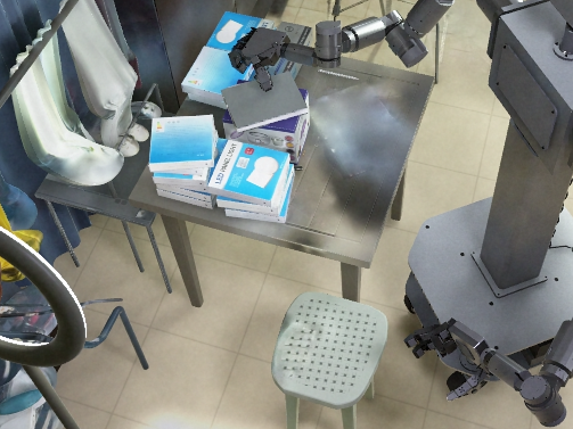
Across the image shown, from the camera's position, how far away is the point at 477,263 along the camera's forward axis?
2.627 meters

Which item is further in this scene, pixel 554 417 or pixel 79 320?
pixel 554 417

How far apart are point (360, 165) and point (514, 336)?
2.177 feet

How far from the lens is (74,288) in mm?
3167

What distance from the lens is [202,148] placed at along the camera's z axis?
2.360 metres

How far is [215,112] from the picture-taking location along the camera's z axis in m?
2.693

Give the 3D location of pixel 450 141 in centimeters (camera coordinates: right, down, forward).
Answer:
(65.5, -29.1, 345.9)

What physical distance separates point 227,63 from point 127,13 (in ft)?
1.491

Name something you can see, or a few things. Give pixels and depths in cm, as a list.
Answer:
- grey slab [254, 109]: 244.2 cm
- green seat [343, 355]: 241.8 cm
- hanging garment [88, 38]: 248.8 cm

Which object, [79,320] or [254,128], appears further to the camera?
[254,128]

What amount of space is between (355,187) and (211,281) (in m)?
0.868

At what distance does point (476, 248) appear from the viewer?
267.2cm

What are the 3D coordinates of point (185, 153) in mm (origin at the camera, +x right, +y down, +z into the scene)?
(-273, -166, 2355)

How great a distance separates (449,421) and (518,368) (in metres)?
0.969

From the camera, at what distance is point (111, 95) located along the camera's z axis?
8.530 ft

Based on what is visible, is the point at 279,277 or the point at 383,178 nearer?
the point at 383,178

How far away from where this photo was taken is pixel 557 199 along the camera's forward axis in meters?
2.258

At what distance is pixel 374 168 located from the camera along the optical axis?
2.527 metres
